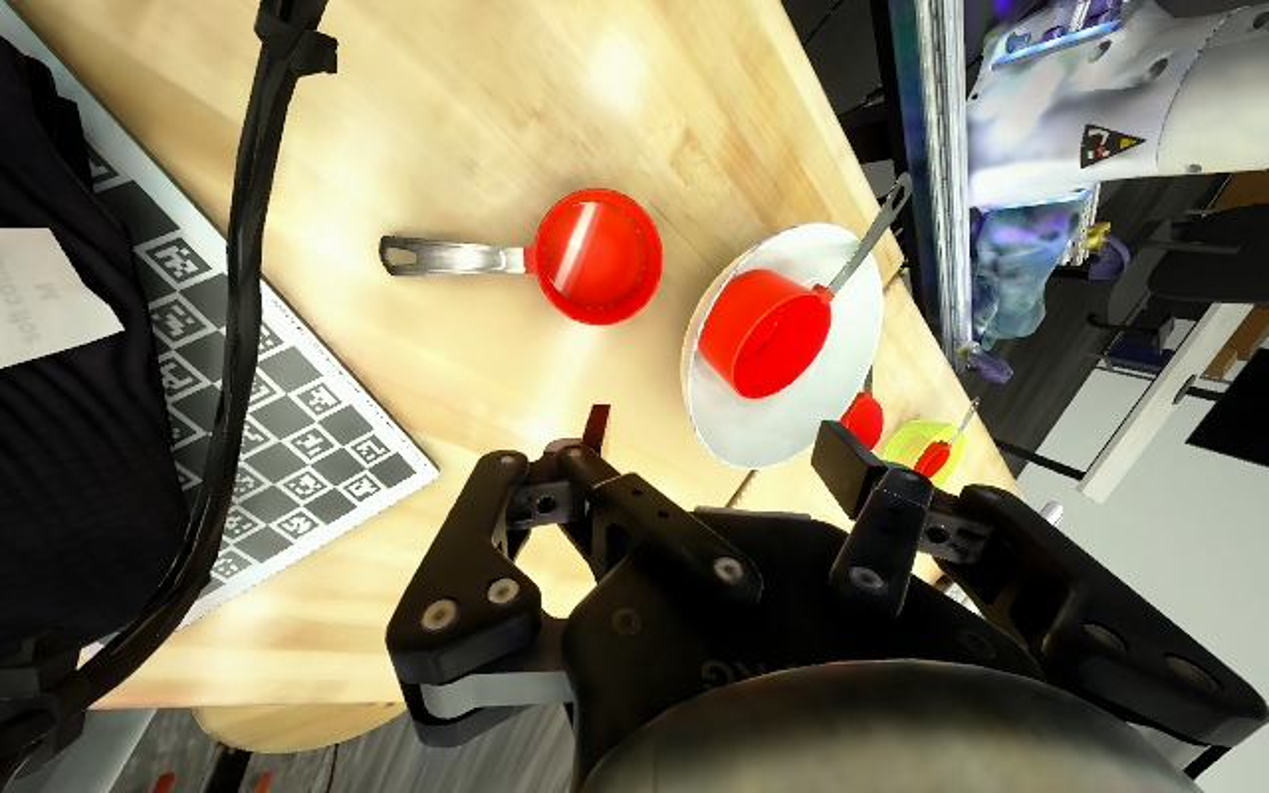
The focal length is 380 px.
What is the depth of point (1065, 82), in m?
0.334
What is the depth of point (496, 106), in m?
0.201
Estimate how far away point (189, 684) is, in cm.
24.3
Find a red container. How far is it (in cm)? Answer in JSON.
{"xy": [601, 246], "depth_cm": 24.0}
